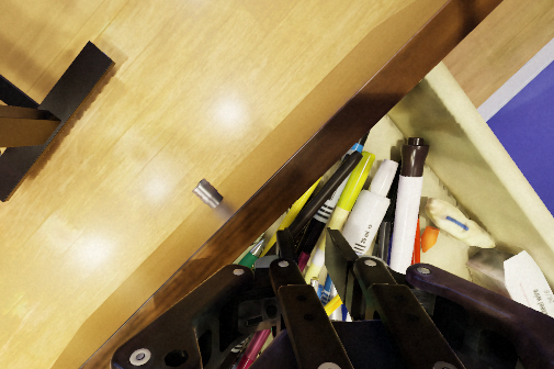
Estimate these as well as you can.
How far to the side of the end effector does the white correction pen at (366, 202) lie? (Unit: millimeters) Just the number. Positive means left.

-60

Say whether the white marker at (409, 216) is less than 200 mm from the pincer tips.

Yes.

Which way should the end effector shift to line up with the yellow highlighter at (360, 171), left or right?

right

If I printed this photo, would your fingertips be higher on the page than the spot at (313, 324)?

Yes.

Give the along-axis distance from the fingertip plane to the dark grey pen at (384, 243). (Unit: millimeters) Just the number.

76

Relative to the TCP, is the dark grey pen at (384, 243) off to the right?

Yes.

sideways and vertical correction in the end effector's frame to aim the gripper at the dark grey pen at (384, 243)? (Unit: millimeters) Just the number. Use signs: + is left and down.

(-80, 32)

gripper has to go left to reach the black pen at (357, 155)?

No.

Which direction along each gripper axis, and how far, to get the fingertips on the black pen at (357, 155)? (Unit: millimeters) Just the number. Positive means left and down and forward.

(-49, -40, 74)

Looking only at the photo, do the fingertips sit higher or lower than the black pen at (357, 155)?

Lower.

